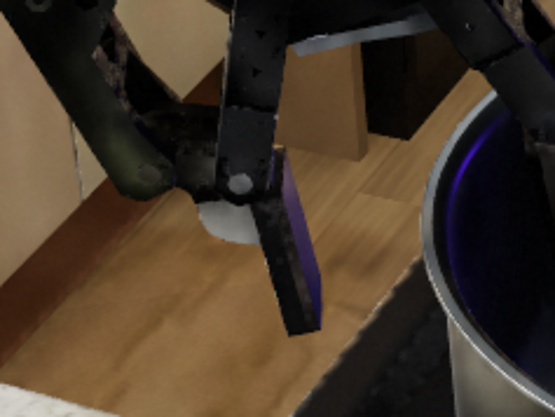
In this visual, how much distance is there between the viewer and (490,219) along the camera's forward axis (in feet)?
2.17

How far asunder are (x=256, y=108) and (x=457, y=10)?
0.05 metres

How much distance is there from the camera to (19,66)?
2.12 meters

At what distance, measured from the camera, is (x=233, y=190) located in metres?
0.59

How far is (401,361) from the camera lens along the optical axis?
0.72 metres

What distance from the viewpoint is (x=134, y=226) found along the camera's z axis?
2.43m

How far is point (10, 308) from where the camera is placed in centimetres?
227.1

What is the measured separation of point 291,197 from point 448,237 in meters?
0.04

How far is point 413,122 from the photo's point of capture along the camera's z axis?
8.210ft

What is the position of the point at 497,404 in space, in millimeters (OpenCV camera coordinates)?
(46, 41, 590)

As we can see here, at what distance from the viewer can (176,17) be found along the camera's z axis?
232.7cm

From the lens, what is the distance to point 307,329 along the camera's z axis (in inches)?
24.29

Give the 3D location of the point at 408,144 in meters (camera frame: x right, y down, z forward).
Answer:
(0.116, -0.057, 2.500)

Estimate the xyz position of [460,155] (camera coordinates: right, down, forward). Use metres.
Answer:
(0.041, -0.012, 0.641)
